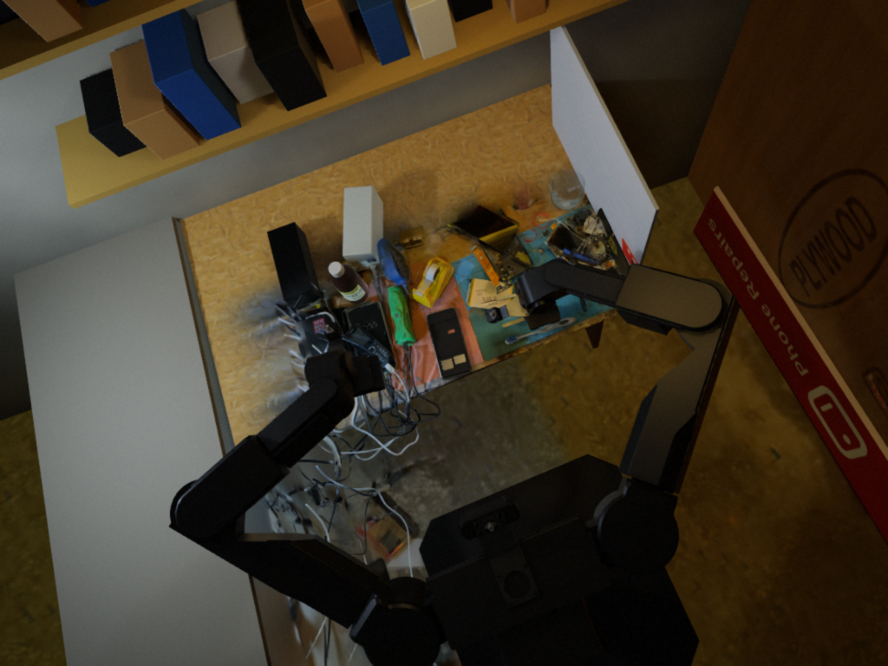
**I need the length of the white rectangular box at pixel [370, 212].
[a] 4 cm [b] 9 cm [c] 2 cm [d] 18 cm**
d

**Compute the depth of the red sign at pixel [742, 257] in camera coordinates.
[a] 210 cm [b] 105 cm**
a

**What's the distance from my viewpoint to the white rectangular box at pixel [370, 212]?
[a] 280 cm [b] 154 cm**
b

